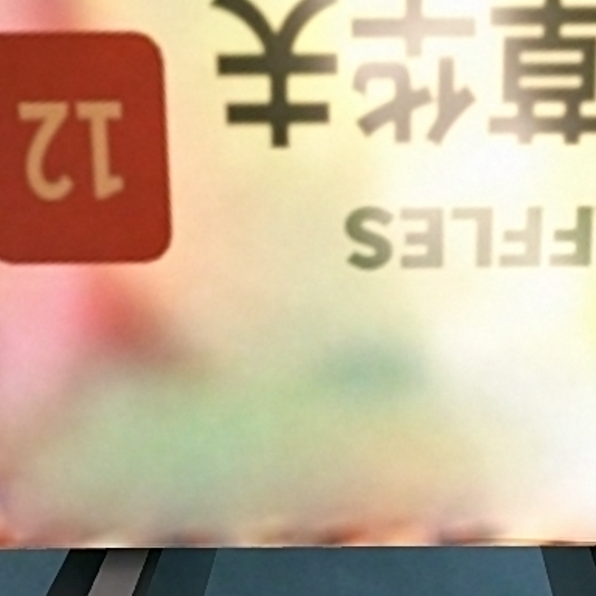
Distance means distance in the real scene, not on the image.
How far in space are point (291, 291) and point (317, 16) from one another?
2.9 centimetres

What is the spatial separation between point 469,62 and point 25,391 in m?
0.060

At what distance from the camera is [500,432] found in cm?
8.0

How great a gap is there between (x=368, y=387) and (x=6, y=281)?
4.1cm

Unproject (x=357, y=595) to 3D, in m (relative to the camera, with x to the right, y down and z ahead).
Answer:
(0.015, 0.071, 0.182)

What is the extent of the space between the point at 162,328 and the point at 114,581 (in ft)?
0.104

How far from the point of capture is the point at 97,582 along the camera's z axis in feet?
0.299

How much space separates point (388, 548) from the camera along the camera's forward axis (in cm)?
17.7

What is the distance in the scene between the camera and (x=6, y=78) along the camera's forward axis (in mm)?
77

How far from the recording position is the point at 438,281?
0.076 meters

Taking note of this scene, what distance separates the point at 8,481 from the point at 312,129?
0.052 metres

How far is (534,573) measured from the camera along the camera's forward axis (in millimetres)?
175

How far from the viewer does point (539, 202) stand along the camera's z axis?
73mm

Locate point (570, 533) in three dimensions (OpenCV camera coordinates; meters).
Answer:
(0.031, 0.027, 0.081)

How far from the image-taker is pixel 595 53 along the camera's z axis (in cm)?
6.8

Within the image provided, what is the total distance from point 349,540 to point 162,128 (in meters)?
0.050

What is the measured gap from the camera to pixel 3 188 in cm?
8.0

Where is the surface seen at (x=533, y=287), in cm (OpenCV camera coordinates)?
(2.5, -0.1, 7.5)
